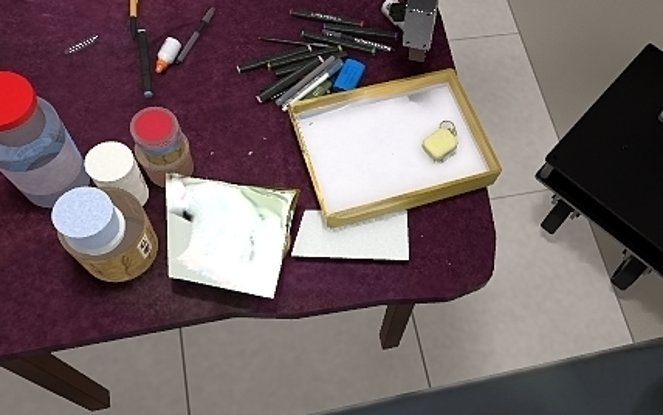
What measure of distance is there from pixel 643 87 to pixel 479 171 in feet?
2.704

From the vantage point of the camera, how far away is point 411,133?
3.865 ft

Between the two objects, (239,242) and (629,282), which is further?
(629,282)

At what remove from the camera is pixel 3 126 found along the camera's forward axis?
91.9 centimetres

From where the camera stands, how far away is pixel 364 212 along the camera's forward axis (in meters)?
1.082

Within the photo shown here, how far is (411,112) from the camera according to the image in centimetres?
119.8

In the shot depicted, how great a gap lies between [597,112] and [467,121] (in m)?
0.648

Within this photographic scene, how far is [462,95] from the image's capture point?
117.0 centimetres

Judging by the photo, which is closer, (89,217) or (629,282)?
(89,217)

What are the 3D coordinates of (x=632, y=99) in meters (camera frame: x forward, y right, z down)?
(1.662, 0.794, -0.287)

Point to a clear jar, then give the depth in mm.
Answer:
[14,135], 948 mm

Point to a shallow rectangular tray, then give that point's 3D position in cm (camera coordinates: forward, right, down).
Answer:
(358,163), at (115.0, 4.9, -7.6)

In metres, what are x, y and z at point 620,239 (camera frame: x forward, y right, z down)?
(1.586, 0.728, 0.079)

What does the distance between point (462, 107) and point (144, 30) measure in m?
0.587

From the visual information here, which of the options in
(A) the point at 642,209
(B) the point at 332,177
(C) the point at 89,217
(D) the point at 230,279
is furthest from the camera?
(A) the point at 642,209

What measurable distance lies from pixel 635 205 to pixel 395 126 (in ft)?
2.378

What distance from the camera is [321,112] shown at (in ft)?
3.889

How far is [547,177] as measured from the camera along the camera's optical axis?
5.449ft

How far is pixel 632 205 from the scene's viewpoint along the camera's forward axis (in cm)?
152.7
